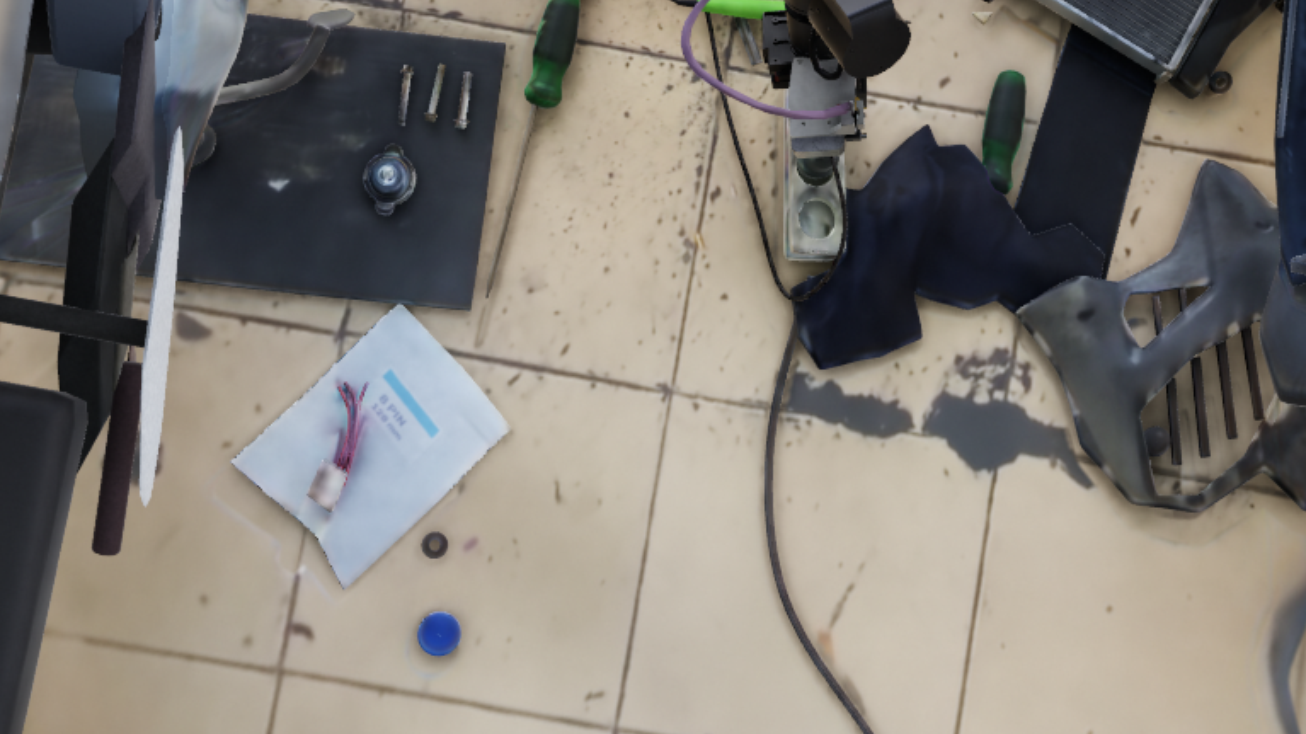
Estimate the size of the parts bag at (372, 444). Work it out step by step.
True size: about 19.2 cm
Opposite edges: (296, 517), (457, 364)
Apparent size = sqrt((457 - 296)^2 + (517 - 364)^2) = 222 px
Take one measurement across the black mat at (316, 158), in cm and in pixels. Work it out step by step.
True size: about 24.4 cm
Opposite edges: (214, 147), (488, 178)
Apparent size = sqrt((488 - 214)^2 + (178 - 147)^2) = 276 px
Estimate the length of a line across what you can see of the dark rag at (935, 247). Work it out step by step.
True size: about 15.3 cm
Opposite edges: (902, 143), (954, 306)
Apparent size = sqrt((954 - 902)^2 + (306 - 143)^2) = 171 px
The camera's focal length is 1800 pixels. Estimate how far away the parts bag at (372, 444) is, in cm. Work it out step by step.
Depth = focal length * true size / apparent size = 1800 * 19.2 / 222 = 155.7 cm
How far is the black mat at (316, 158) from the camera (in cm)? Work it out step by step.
Depth = focal length * true size / apparent size = 1800 * 24.4 / 276 = 159.1 cm
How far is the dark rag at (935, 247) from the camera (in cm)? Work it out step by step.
Depth = focal length * true size / apparent size = 1800 * 15.3 / 171 = 161.1 cm
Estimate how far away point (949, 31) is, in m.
1.64
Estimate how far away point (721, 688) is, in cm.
157.1
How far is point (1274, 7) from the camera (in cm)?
165.0
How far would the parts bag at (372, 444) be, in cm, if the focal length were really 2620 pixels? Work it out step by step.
Depth = focal length * true size / apparent size = 2620 * 19.2 / 222 = 226.6 cm
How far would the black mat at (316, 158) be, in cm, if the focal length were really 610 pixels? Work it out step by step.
Depth = focal length * true size / apparent size = 610 * 24.4 / 276 = 53.9 cm
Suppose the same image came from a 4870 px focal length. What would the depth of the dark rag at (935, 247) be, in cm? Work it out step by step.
Depth = focal length * true size / apparent size = 4870 * 15.3 / 171 = 435.7 cm
